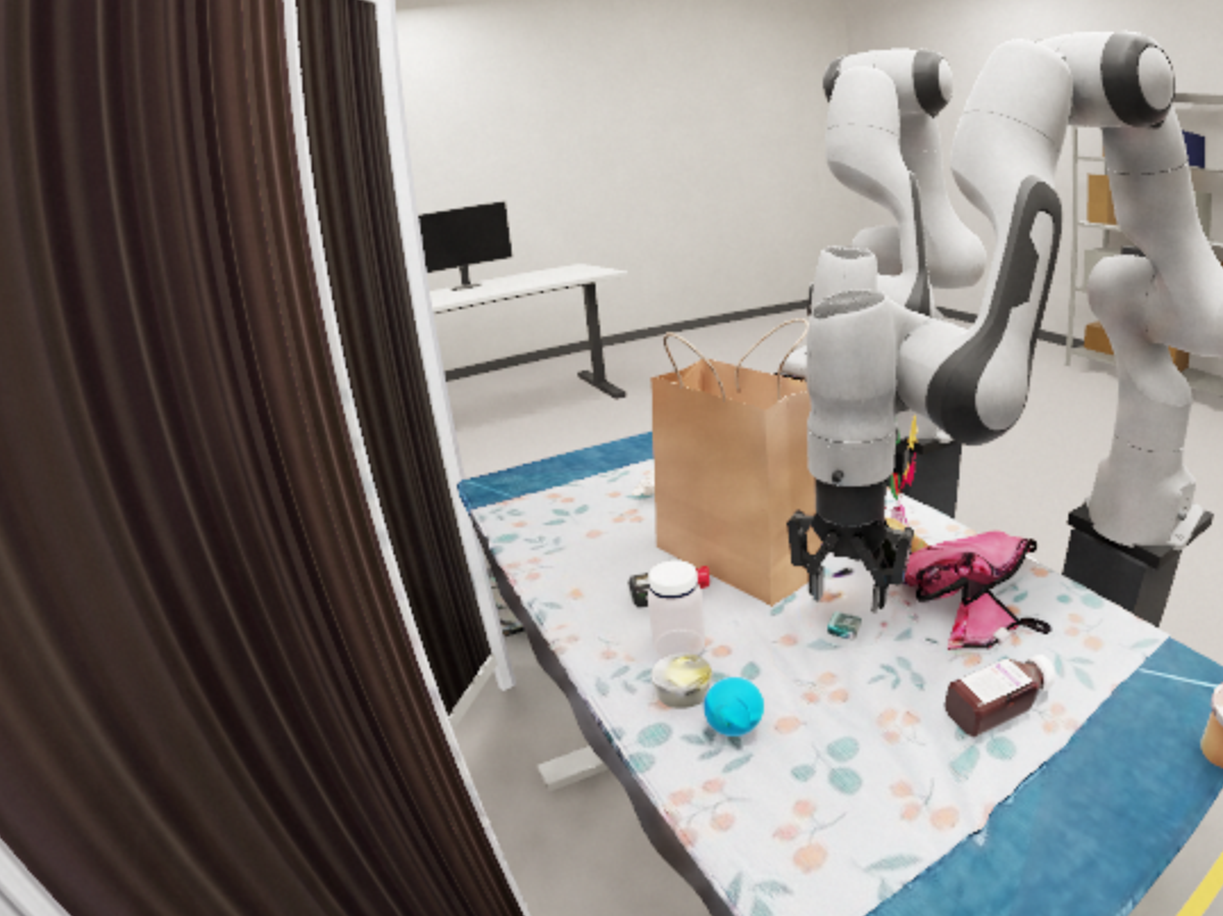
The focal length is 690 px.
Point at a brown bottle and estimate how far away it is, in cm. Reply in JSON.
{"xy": [985, 696], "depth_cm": 57.7}
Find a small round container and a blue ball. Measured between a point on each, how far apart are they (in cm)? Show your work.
Small round container: pixel (685, 687), depth: about 67.0 cm
Blue ball: pixel (724, 701), depth: about 61.1 cm
Offset in the image plane: about 3.4 cm
Depth offset = 67.0 - 61.1 = 5.9 cm
Distance = sqrt(offset in the image plane^2 + depth offset^2) = sqrt(3.4^2 + 5.9^2) = 6.8 cm
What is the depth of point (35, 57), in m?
0.156
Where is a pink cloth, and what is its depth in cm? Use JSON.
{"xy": [987, 614], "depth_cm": 73.8}
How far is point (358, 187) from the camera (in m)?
1.191
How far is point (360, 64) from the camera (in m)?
1.148
